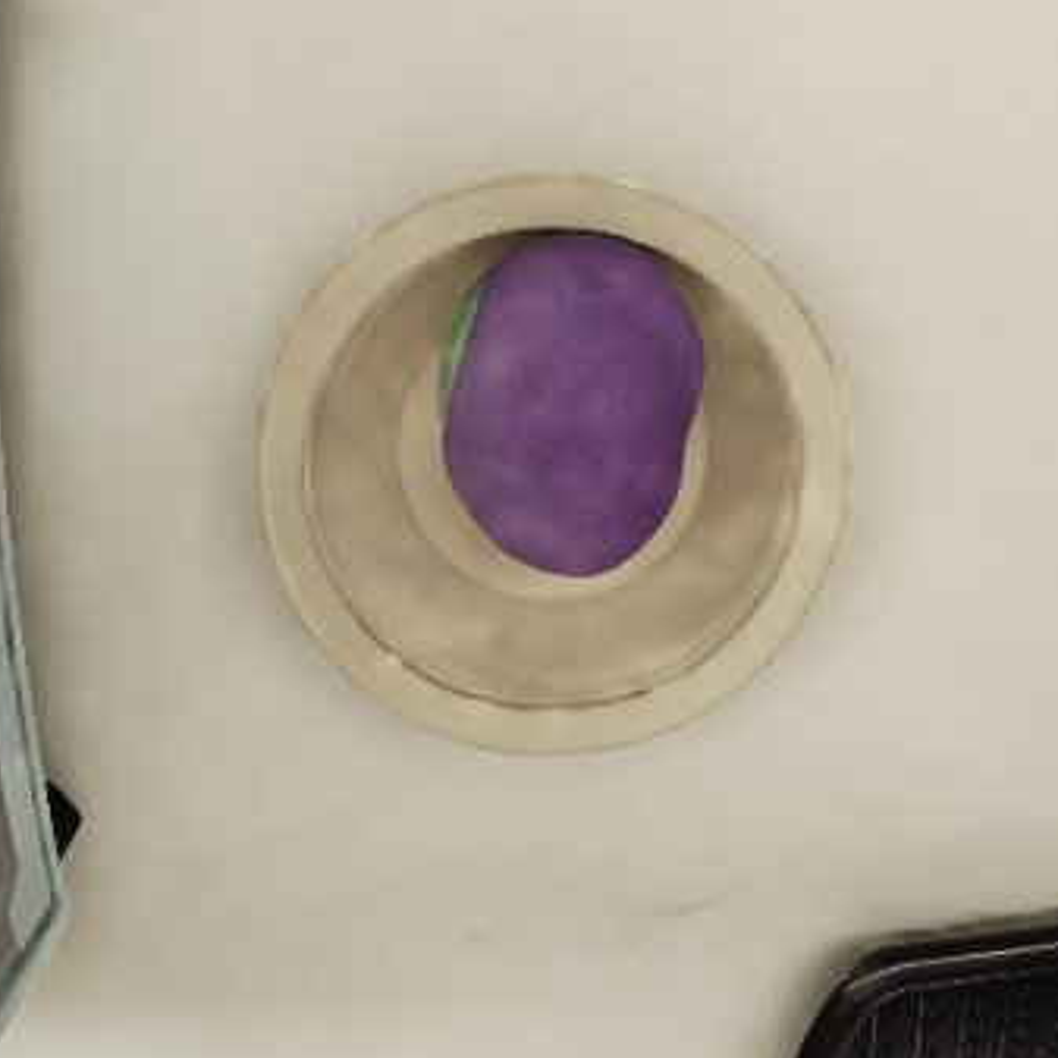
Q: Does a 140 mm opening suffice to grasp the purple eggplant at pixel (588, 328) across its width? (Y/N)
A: Y
